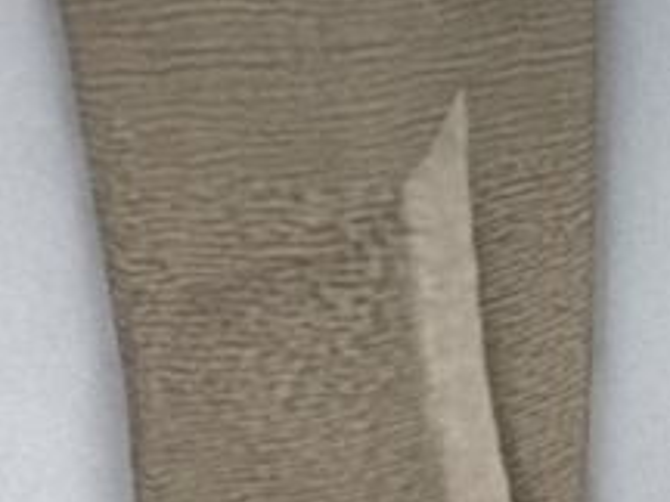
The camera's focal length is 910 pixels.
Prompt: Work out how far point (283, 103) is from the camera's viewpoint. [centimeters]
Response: 15.6 cm

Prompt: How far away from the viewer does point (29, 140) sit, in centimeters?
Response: 18.0 cm

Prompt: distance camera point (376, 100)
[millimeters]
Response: 154 mm

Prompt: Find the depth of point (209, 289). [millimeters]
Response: 174 mm

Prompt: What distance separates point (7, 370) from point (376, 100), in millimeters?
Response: 90 mm

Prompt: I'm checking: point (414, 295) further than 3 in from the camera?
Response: yes

